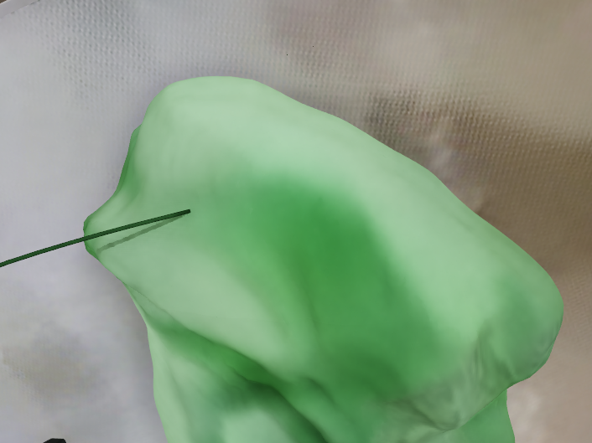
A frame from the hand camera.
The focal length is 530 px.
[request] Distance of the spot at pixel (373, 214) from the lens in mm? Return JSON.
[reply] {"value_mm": 115}
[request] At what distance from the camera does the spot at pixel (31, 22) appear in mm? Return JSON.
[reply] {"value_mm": 155}
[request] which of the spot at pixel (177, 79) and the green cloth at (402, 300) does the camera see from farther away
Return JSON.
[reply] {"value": "spot at pixel (177, 79)"}
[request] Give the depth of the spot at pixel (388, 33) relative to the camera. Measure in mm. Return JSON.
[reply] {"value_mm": 163}
